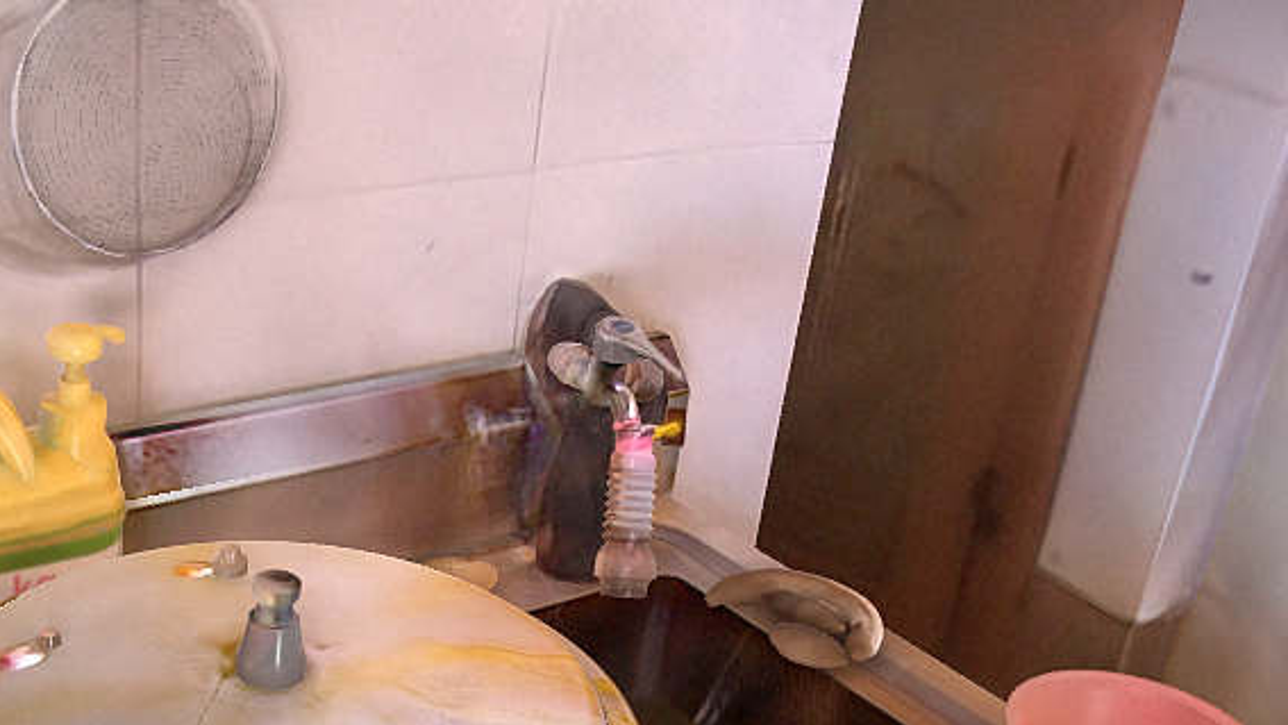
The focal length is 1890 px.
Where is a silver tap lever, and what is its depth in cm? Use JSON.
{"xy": [628, 342], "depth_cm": 115.6}
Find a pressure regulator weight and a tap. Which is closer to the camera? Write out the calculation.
Pressure regulator weight: pixel (276, 592), depth ≈ 73.6 cm
Tap: pixel (609, 382), depth ≈ 117.8 cm
Compare the depths: 73.6 < 117.8
Answer: pressure regulator weight
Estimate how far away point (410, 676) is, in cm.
77.8
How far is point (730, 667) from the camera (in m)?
1.35
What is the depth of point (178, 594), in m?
0.82
